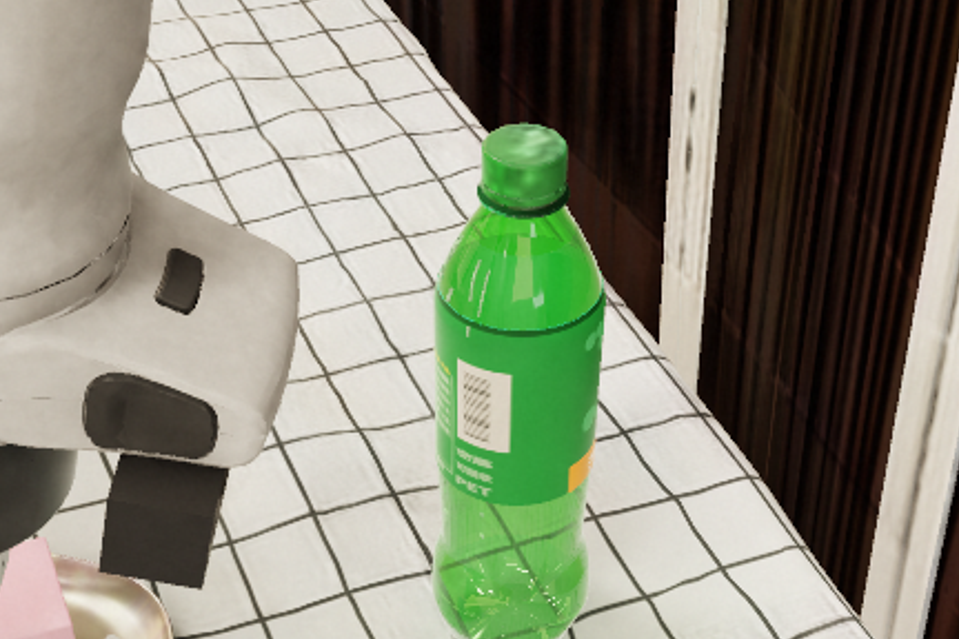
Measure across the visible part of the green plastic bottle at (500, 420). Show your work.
Actual size ≈ 6.0 cm
Edge pixels: (435, 420), (596, 421)
Size in the image = √((596 - 435)² + (421 - 420)²) = 161 px
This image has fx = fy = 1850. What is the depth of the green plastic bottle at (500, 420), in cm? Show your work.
Depth = focal length · actual size / size in the image = 1850 · 6.0 / 161 = 68.9 cm
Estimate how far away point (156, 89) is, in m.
1.116
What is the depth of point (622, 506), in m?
0.816
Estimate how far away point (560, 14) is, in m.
1.535
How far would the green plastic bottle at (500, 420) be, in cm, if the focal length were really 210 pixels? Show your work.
Depth = focal length · actual size / size in the image = 210 · 6.0 / 161 = 7.8 cm
